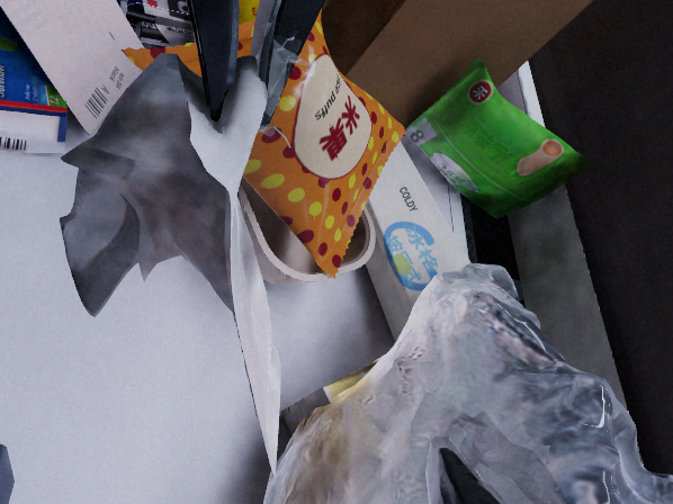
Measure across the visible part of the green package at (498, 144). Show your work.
Real size ≈ 10.9 cm
Opposite edges: (455, 188), (528, 115)
Size in pixels = sqrt((528 - 455)^2 + (188 - 115)^2) = 103 px
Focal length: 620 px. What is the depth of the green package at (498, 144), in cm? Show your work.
Depth = focal length * real size / size in pixels = 620 * 10.9 / 103 = 65.6 cm
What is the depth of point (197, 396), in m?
0.414
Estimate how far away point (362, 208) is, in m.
0.473
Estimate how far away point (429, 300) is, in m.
0.448
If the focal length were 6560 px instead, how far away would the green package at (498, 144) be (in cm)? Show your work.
Depth = focal length * real size / size in pixels = 6560 * 10.9 / 103 = 694.2 cm
